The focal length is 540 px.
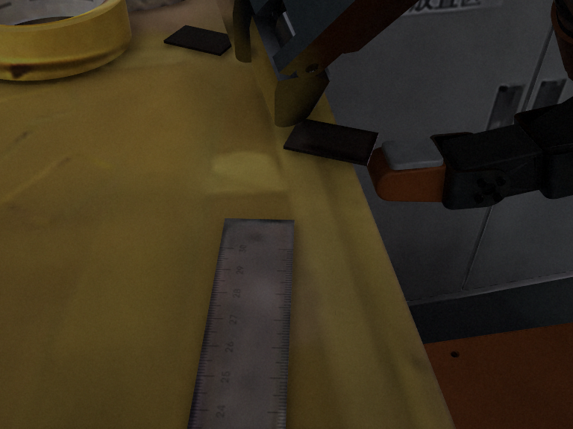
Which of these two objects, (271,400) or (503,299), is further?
(503,299)

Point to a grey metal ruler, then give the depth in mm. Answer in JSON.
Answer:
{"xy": [262, 267], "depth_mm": 183}

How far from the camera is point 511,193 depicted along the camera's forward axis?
0.245m

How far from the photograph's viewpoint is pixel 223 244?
191 mm

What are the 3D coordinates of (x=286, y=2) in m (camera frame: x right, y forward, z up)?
(0.000, 0.176, 0.069)

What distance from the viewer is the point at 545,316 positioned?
1.130m

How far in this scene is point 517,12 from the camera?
716 millimetres

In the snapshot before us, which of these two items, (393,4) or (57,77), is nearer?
(393,4)

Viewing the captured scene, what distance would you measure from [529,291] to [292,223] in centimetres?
112.8

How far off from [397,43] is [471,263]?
550mm

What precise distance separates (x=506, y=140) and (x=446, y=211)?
74.0 cm

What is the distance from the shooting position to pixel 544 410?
2.148ft

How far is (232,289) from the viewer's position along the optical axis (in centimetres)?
17.6

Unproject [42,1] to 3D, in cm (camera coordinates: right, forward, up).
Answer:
(-14.7, 32.6, 12.9)

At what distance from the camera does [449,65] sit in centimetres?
75.1

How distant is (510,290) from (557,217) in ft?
0.711

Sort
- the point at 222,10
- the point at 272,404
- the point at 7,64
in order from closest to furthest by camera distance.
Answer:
the point at 272,404, the point at 222,10, the point at 7,64

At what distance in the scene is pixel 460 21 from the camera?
0.708m
